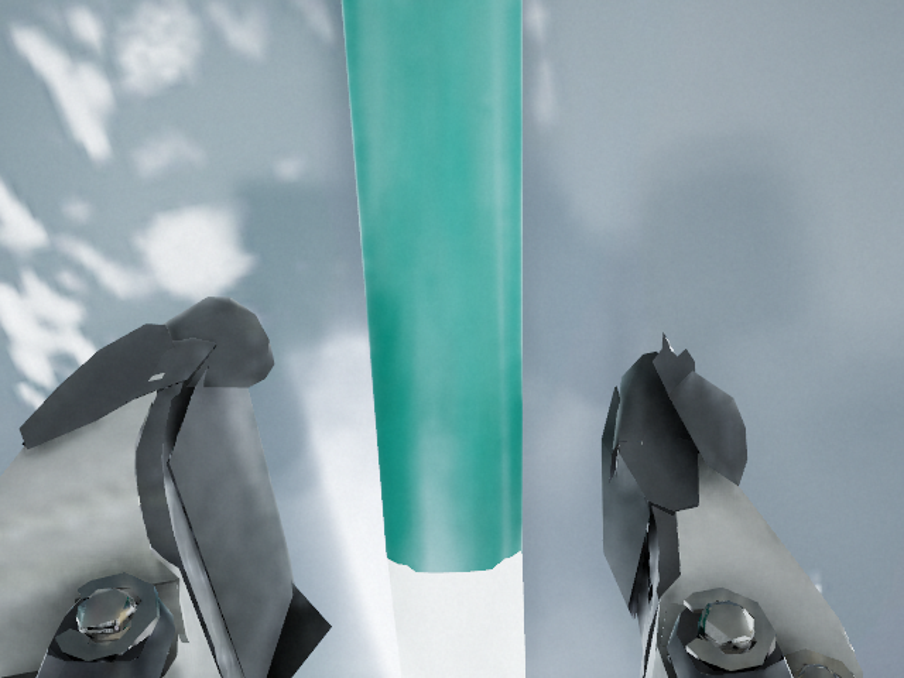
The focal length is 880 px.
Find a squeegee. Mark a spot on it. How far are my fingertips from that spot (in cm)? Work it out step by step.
Where the fingertips would meet: at (443, 398), depth ≈ 13.3 cm
Squeegee: at (468, 373), depth ≈ 11.4 cm
Ahead = object depth − fingertip depth = 11.4 − 13.3 = -1.9 cm
Right of the fingertips ≈ 0.3 cm
Down from the fingertips ≈ -0.5 cm
Distance = √(ahead² + right² + down²) = √((-1.9)² + 0.3² + (-0.5)²) = 2.0 cm
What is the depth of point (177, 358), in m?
0.096
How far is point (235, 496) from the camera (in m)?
0.105
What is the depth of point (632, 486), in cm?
10.9
